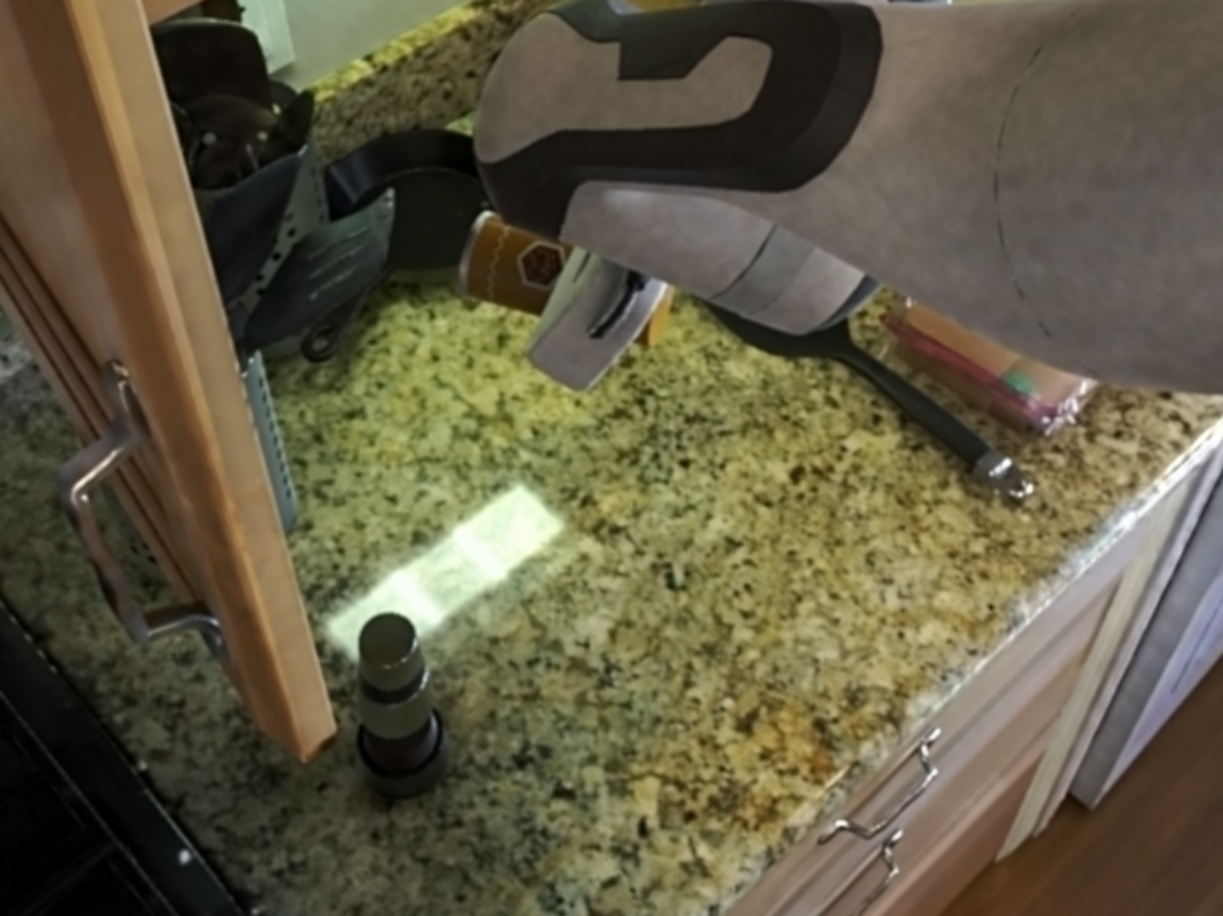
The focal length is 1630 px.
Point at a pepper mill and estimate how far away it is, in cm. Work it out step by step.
Pixel: (412, 770)
Edges: (356, 761), (448, 740)
Size in pixels = sqrt((448 - 356)^2 + (761 - 740)^2) = 94 px
True size ≈ 5.6 cm
Depth = focal length * true size / size in pixels = 1630 * 5.6 / 94 = 97.1 cm
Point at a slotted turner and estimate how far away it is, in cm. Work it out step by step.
Pixel: (283, 316)
Edges: (243, 329), (393, 216)
Size in pixels = sqrt((393 - 243)^2 + (329 - 216)^2) = 188 px
True size ≈ 11.4 cm
Depth = focal length * true size / size in pixels = 1630 * 11.4 / 188 = 98.8 cm
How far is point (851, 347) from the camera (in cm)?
123.3
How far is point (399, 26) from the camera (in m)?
1.312
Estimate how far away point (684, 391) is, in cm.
121.3
